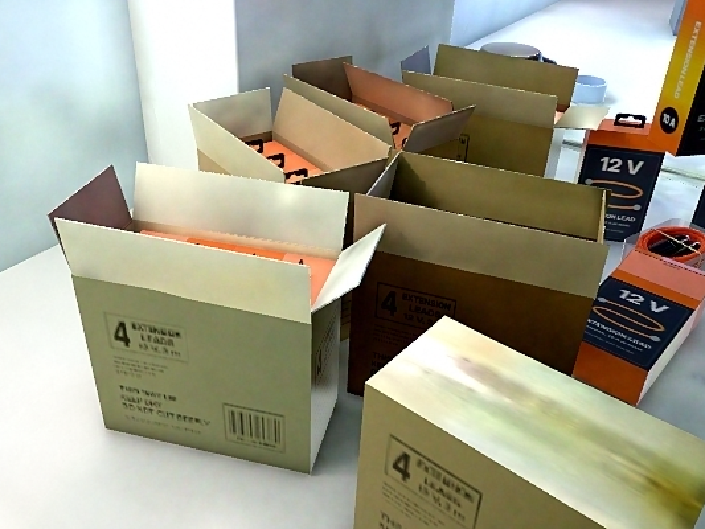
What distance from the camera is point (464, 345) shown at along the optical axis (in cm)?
53.6

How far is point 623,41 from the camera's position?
2.161 metres

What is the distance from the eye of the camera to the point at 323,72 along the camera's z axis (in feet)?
3.273

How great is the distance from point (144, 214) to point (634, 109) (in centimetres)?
132.7

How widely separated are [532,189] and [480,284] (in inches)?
4.93

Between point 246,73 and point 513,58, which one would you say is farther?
point 513,58

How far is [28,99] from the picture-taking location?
0.897 meters

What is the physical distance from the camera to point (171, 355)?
0.623 m

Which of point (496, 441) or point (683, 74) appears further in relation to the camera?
point (683, 74)

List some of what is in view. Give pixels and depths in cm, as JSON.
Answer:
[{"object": "brown carton", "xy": [258, 331], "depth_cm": 58.3}]

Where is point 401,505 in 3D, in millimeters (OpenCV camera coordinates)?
(38, 190, 530)

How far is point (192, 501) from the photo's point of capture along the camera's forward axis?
63.4cm

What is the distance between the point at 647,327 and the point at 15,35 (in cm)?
86.9

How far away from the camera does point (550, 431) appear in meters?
0.461

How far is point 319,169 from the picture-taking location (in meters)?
0.835

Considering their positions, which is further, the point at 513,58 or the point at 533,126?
the point at 513,58

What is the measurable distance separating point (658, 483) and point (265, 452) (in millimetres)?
369

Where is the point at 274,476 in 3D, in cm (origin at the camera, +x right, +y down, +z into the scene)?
(-7.7, 21.0, 66.3)
